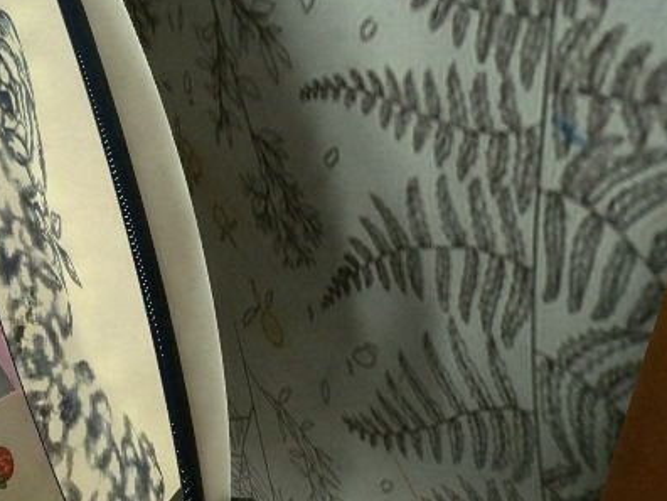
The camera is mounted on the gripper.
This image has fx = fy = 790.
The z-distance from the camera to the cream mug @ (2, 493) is 421 millimetres.
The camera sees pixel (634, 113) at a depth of 87 millimetres.
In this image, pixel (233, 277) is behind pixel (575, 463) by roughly 66 millimetres.
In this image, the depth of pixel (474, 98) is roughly 104 millimetres.
